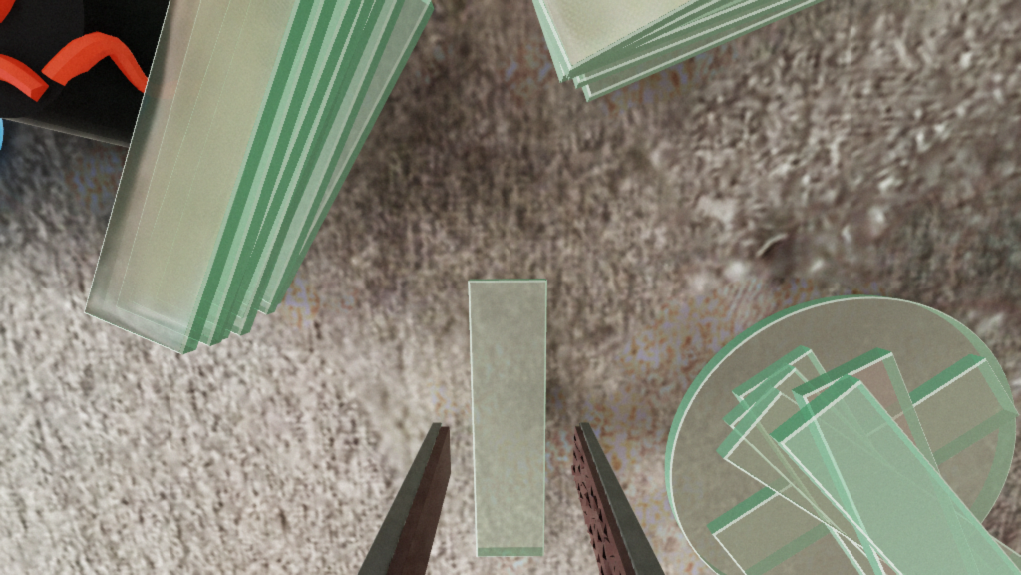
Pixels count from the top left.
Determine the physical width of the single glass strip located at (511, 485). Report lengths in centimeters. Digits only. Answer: 2.9
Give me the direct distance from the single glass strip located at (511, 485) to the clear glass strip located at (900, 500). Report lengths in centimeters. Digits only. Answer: 12.8
